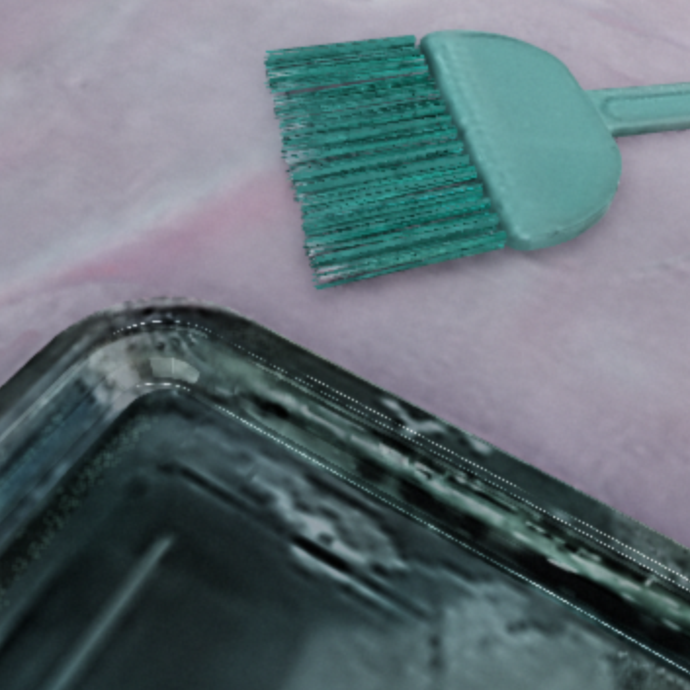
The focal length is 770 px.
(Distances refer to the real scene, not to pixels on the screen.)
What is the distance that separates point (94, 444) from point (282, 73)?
164 mm

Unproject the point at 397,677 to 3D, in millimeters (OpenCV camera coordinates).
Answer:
(12, 77, 183)

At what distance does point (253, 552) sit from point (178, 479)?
2.9 centimetres

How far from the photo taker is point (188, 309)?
0.219m

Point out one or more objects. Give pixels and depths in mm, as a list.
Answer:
- green brush [511, 96]: 293 mm

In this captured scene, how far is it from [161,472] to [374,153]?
0.452 feet

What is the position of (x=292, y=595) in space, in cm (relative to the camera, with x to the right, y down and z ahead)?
(-1.3, 6.1, 19.3)

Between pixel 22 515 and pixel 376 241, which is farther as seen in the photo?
pixel 376 241

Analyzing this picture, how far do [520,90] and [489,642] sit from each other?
203 mm

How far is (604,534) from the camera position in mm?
184

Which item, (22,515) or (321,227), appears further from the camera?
(321,227)

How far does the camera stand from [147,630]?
0.619 feet

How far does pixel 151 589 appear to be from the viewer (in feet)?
0.636

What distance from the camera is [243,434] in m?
0.217

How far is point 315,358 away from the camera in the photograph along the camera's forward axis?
21.1 cm

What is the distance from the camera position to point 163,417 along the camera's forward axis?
22.0 centimetres

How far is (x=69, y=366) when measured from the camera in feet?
0.684

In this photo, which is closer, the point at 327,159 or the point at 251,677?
the point at 251,677
